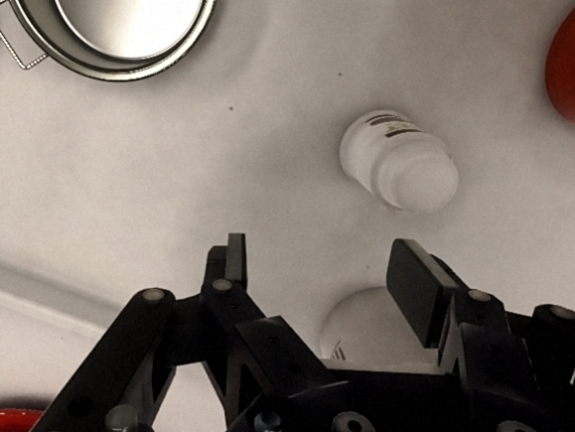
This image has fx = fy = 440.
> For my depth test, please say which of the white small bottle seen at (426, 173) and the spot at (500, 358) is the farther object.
The white small bottle seen at (426, 173), I'd say.
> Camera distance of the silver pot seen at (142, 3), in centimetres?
22.0 centimetres or so.
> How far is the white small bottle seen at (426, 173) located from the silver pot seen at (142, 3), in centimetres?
Straight line: 16.6 centimetres.
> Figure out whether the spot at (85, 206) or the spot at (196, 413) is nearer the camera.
The spot at (85, 206) is closer to the camera.
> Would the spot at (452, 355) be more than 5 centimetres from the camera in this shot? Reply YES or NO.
YES.
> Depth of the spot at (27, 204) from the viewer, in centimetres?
Approximately 25.4 centimetres.
